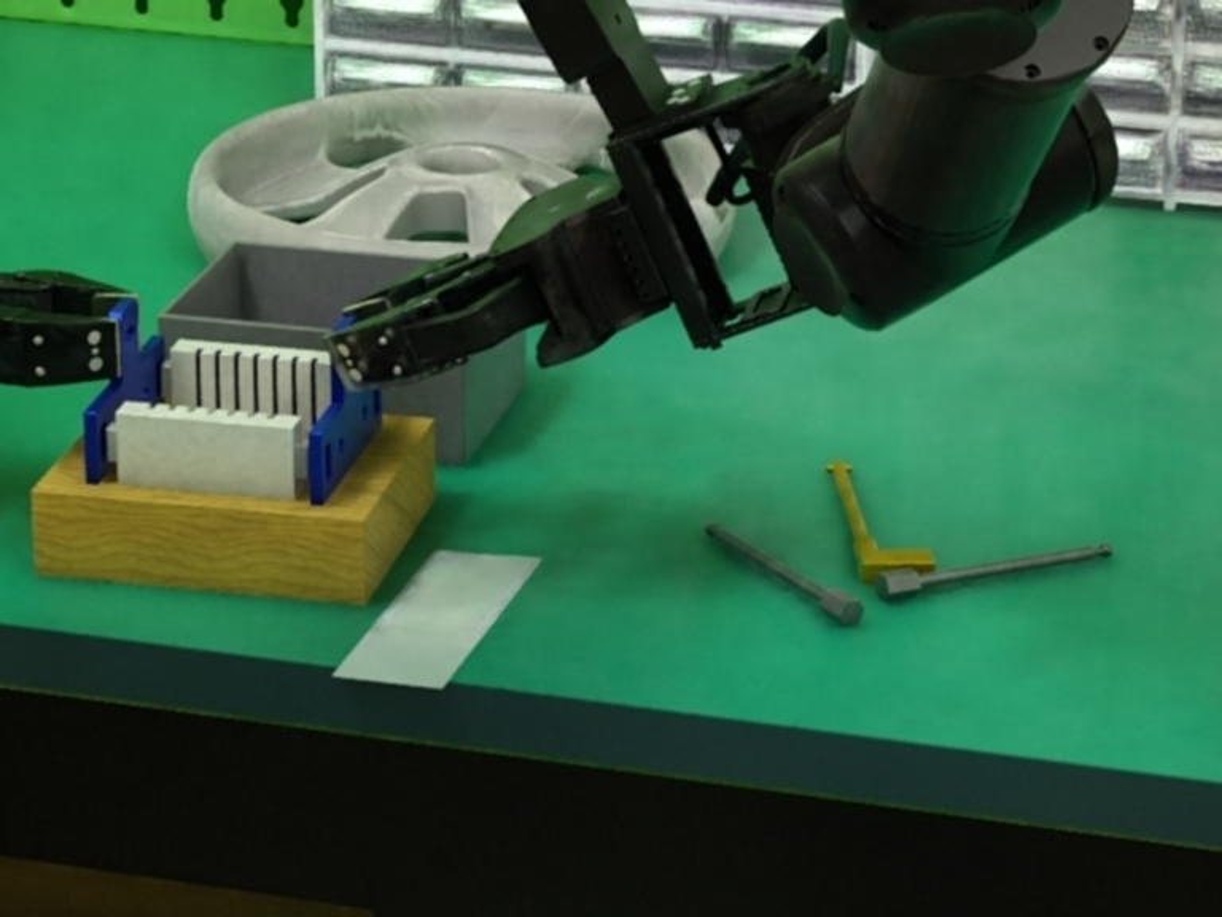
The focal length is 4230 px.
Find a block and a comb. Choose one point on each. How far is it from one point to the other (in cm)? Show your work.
Block: pixel (201, 553), depth ≈ 183.9 cm
Comb: pixel (271, 452), depth ≈ 183.0 cm
Gap in the image plane ≈ 5.3 cm
Depth gap = 183.9 - 183.0 = 0.9 cm
Distance = √(gap in the image plane² + depth gap²) = √(5.3² + 0.9²) = 5.4 cm
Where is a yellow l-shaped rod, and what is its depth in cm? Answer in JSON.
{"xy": [861, 545], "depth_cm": 187.4}
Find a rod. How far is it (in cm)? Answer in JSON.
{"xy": [888, 585], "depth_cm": 183.3}
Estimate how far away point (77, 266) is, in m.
2.24
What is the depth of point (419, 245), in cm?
214.2
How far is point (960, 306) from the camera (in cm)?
219.5
